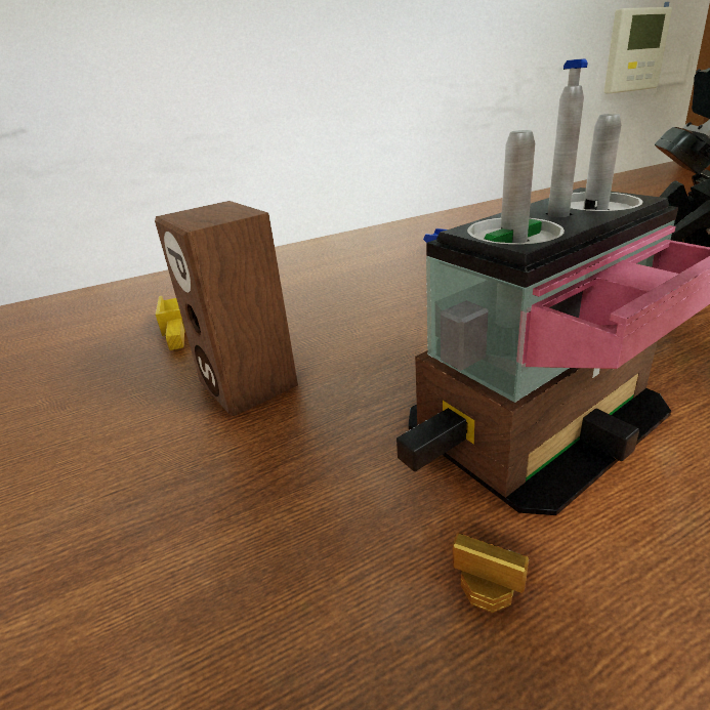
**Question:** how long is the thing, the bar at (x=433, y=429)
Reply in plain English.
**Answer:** I'd put the bar at (x=433, y=429) at 0.038m.

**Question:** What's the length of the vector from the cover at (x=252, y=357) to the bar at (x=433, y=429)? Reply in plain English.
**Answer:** Roughly 0.134m.

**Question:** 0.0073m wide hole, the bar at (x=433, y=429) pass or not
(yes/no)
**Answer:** No

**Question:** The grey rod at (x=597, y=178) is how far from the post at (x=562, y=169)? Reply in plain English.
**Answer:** Best guess: 0.034m.

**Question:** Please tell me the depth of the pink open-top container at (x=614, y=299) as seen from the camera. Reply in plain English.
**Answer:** It's 0.207m away.

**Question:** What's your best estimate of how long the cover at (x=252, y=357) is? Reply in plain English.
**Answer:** Estimated 0.134m.

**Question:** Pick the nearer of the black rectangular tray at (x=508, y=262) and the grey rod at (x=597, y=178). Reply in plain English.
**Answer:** The black rectangular tray sits closer.

